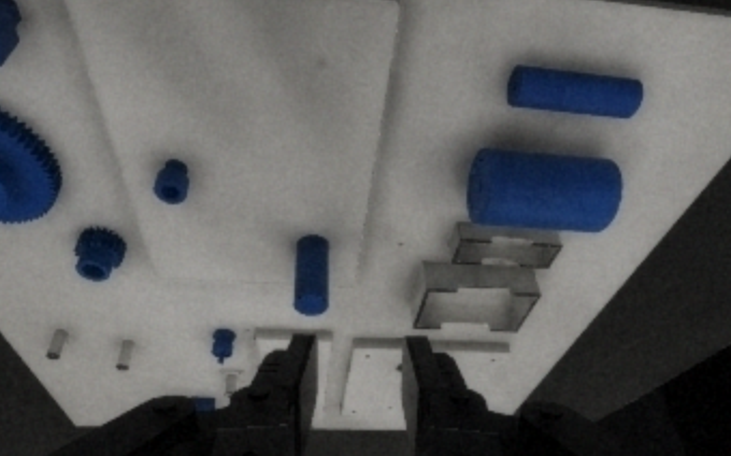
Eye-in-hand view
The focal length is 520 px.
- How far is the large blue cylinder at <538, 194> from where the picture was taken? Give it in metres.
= 0.217
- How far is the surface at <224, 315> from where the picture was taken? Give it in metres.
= 0.320
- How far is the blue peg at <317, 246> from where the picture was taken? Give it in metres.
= 0.248
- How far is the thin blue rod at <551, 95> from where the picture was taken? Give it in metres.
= 0.203
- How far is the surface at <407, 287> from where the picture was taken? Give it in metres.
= 0.307
